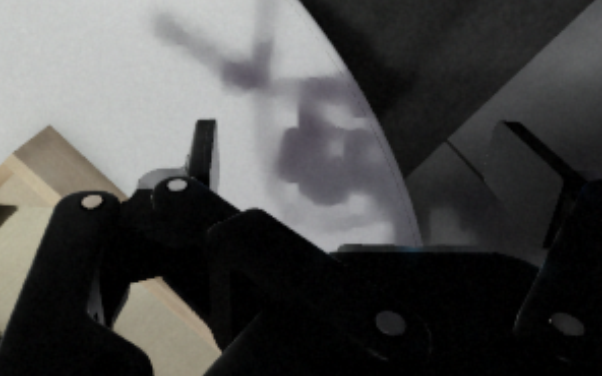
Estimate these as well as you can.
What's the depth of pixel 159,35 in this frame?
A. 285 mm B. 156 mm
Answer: A
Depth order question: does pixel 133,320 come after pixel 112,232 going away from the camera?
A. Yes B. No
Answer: A
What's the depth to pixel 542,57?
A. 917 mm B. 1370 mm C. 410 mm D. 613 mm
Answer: B
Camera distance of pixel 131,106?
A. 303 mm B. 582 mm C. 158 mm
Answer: A
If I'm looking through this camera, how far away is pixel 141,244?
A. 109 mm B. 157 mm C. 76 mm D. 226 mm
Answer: A
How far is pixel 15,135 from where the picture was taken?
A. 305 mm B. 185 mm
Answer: A
